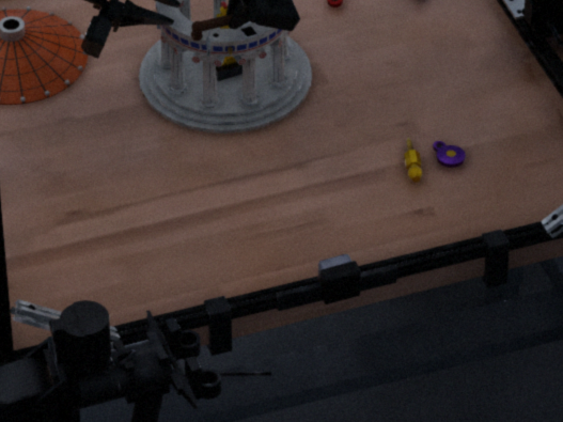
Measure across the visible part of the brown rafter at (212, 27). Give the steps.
True span ≈ 5.0 cm
Opposite edges: (191, 32), (228, 24)
Span in the image = sqrt((228 - 191)^2 + (32 - 24)^2) = 38 px
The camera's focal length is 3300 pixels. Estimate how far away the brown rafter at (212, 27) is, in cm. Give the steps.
Depth = focal length * true span / span in the image = 3300 * 5.0 / 38 = 434.2 cm
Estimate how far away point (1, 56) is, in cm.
451.0
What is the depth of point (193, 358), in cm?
379.5
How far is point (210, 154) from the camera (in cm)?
439.4
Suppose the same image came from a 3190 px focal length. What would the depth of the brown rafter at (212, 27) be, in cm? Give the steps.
Depth = focal length * true span / span in the image = 3190 * 5.0 / 38 = 419.7 cm
